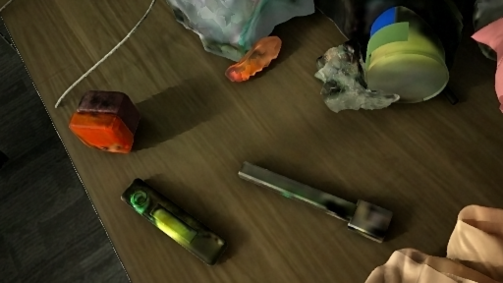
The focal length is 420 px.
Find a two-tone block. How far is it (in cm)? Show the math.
Position in the image: (107, 111)
Opposite edges: (77, 111), (136, 129)
Size in pixels = √((136 - 77)² + (129 - 111)²) = 62 px
Real size ≈ 5.5 cm
Distance from the camera = focal length × real size / size in pixels = 420 × 5.5 / 62 = 37.3 cm
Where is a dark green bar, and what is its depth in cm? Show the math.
Position in the image: (155, 206)
Opposite edges: (165, 232), (183, 209)
Size in pixels = √((183 - 165)² + (232 - 209)²) = 29 px
Real size ≈ 2.5 cm
Distance from the camera = focal length × real size / size in pixels = 420 × 2.5 / 29 = 36.2 cm
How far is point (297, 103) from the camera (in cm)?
41.6
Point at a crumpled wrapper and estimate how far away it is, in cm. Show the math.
Position in the image: (336, 73)
Opposite edges: (326, 51), (369, 109)
Size in pixels = √((369 - 326)² + (109 - 51)²) = 72 px
Real size ≈ 7.1 cm
Distance from the camera = focal length × real size / size in pixels = 420 × 7.1 / 72 = 41.4 cm
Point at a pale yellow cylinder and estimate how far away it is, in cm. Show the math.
Position in the image: (419, 68)
Opposite edges: (407, 7), (407, 103)
Size in pixels = 103 - 7 = 96 px
Real size ≈ 8.6 cm
Distance from the camera = focal length × real size / size in pixels = 420 × 8.6 / 96 = 37.6 cm
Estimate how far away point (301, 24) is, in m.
0.46
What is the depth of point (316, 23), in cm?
46.0
